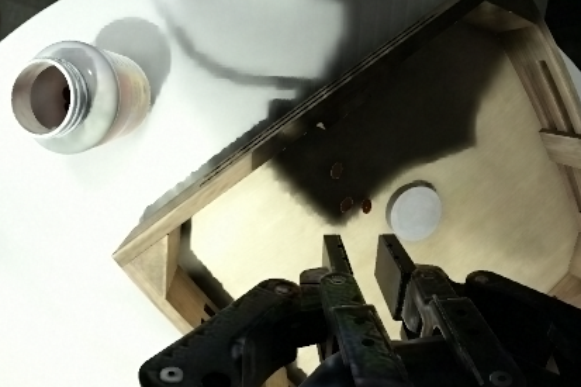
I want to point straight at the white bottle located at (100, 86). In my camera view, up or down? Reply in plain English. Up in the wrist-cam view.
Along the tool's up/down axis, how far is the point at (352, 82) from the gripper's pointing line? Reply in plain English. That's 7.5 cm up, gripper frame.
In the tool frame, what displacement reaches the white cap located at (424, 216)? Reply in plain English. You'd move 6.5 cm to the right, 1.4 cm down and 8.5 cm forward.
